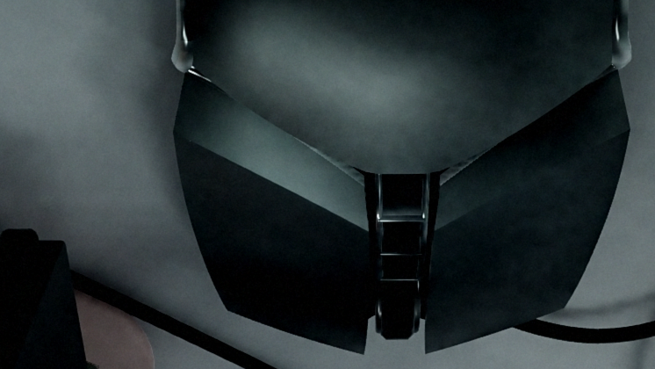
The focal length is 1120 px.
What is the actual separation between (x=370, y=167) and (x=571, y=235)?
38 mm

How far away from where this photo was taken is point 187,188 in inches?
6.29

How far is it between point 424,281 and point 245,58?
0.068 meters

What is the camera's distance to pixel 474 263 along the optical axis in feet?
0.557

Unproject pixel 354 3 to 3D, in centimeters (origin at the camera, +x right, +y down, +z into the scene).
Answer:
(0.3, -2.1, 13.2)

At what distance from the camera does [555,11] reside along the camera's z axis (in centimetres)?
13.4

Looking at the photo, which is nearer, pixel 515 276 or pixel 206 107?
pixel 206 107

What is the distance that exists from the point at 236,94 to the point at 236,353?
4.23 inches

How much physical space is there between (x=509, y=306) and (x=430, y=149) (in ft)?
0.176

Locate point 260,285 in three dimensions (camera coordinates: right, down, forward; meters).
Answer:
(-0.011, 0.016, 0.186)

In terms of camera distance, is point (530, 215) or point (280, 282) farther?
point (280, 282)

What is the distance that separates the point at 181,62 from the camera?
145 mm

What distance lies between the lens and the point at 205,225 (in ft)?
0.555

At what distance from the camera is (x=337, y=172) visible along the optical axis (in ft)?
0.505

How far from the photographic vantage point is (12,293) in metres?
0.117

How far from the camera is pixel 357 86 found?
13.9 centimetres

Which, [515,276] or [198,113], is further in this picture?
[515,276]
